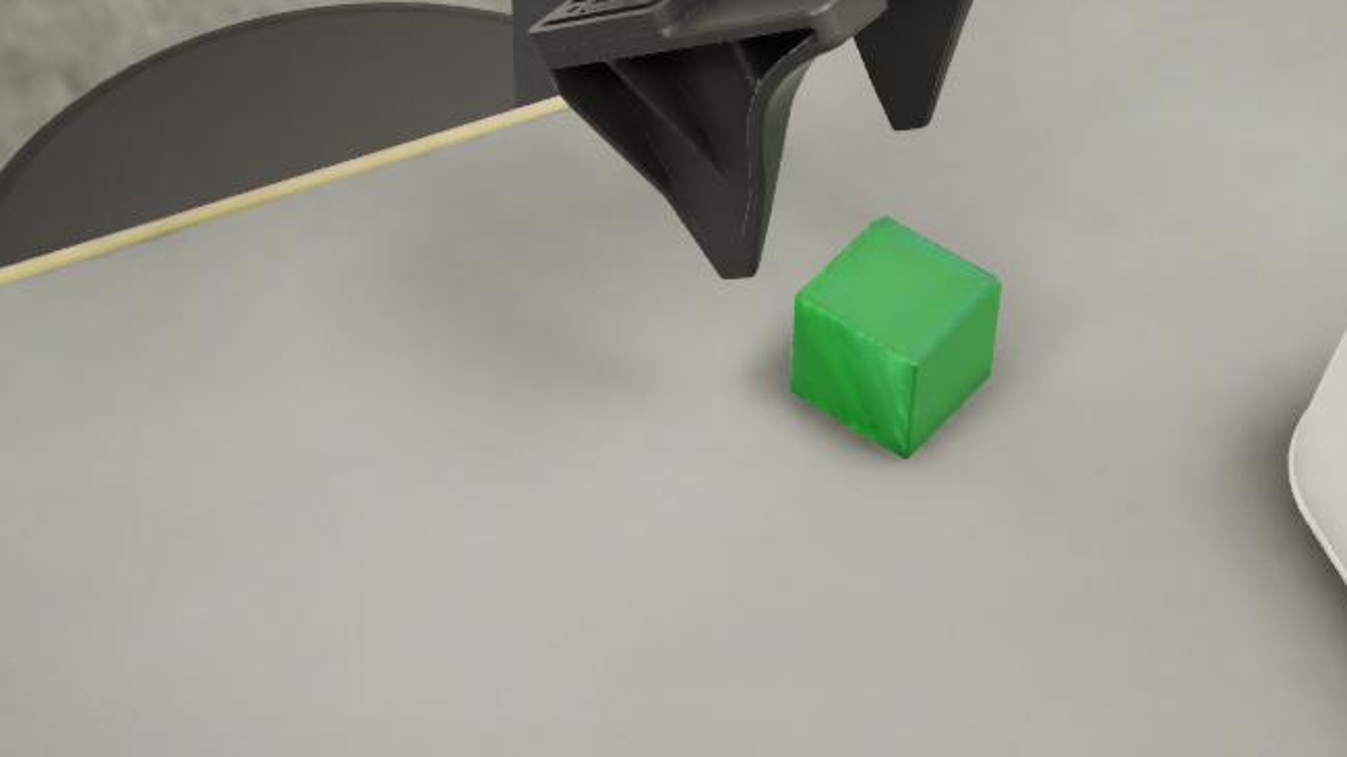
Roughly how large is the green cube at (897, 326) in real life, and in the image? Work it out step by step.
Physical size ≈ 5.3 cm
Endpoints: (842, 421), (944, 248)
Apparent size = √((944 − 842)² + (421 − 248)²) = 201 px
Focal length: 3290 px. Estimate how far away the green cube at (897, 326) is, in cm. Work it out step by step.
Distance from the camera = focal length × physical size / apparent size = 3290 × 5.3 / 201 = 86.8 cm
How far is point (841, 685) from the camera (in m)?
0.815
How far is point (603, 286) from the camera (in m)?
0.905
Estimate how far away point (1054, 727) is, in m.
0.808
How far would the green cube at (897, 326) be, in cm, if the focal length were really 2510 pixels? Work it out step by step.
Distance from the camera = focal length × physical size / apparent size = 2510 × 5.3 / 201 = 66.2 cm
